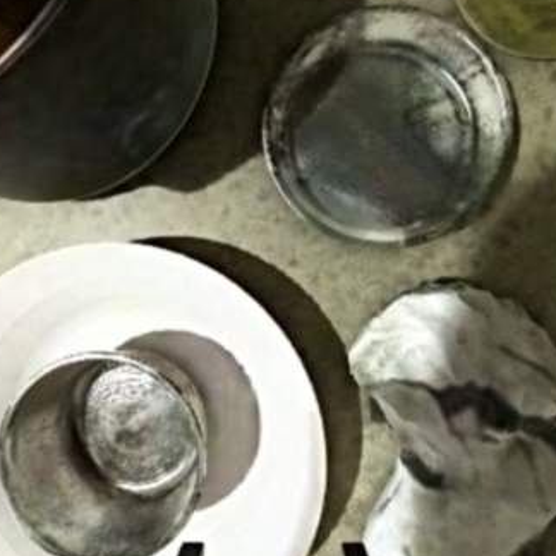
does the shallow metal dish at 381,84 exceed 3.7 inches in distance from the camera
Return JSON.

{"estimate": true}

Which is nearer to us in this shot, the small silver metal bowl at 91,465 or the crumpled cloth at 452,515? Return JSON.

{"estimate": "crumpled cloth"}

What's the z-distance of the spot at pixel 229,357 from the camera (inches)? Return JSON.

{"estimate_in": 9.5}

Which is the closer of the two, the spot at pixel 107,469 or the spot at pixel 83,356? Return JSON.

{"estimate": "spot at pixel 83,356"}

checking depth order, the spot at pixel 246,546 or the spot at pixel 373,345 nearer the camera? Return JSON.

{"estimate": "spot at pixel 373,345"}

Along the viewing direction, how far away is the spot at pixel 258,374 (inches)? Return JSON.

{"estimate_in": 9.1}

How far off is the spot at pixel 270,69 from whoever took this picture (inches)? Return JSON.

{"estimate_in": 8.9}

